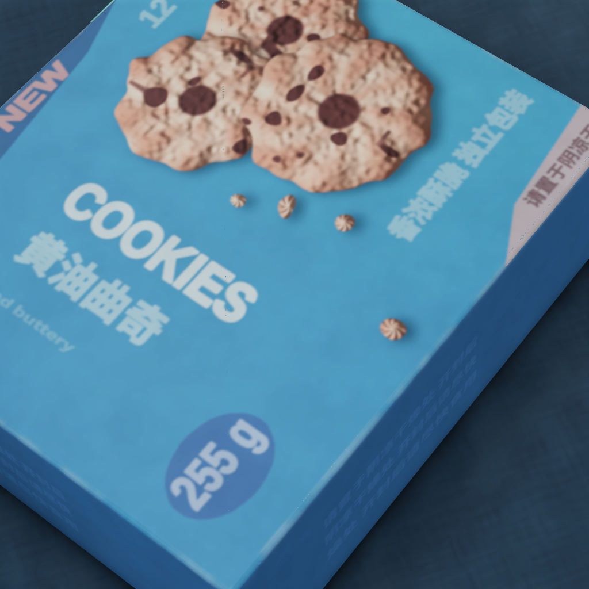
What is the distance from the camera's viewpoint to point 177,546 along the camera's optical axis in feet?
1.35

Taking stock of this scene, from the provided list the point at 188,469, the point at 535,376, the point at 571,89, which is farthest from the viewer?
the point at 571,89

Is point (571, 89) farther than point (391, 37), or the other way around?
point (571, 89)

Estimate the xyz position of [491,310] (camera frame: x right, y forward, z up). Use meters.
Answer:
(0.049, 0.455, -0.004)

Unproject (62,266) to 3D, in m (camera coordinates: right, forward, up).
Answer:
(-0.058, 0.452, 0.007)

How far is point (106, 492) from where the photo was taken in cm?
41.9

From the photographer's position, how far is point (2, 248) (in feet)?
1.50

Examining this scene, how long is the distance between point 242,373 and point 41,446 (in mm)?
50

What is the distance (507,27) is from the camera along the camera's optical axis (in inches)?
21.81

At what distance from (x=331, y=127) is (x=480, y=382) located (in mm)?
78

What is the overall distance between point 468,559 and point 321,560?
0.04 meters

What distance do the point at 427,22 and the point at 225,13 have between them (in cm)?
5.5

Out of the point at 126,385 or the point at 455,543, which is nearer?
the point at 126,385

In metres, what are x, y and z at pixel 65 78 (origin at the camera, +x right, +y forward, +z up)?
(-0.061, 0.483, 0.057)

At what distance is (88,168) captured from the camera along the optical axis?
0.47m

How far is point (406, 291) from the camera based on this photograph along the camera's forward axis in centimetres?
44.3

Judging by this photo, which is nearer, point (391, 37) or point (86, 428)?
point (86, 428)

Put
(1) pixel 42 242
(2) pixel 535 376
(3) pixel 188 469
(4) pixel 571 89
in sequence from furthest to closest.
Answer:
1. (4) pixel 571 89
2. (2) pixel 535 376
3. (1) pixel 42 242
4. (3) pixel 188 469

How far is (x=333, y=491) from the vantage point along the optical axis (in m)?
0.43

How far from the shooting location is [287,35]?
486mm

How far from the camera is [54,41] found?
1.838 feet

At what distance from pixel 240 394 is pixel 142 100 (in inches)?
3.63

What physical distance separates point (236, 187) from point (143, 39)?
0.181 feet
